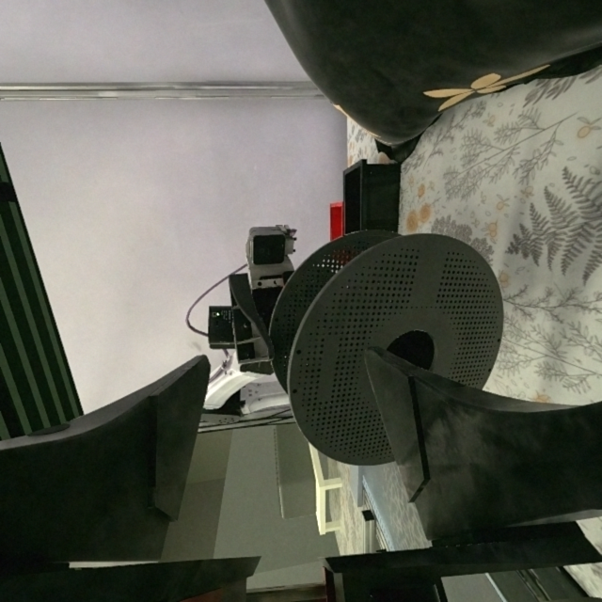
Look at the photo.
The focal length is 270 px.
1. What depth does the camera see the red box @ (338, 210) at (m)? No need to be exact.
The red box @ (338, 210) has a depth from the camera of 0.73 metres.
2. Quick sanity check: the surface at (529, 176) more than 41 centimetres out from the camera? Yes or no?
No
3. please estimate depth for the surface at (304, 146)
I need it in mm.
From the viewpoint of this photo, the surface at (304, 146) is 831 millimetres away.
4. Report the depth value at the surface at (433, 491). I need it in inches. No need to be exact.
The z-distance from the camera to the surface at (433, 491) is 4 inches.
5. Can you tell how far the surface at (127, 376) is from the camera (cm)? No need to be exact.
The distance from the camera to the surface at (127, 376) is 93 centimetres.
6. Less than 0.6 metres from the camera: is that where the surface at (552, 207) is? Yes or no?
Yes
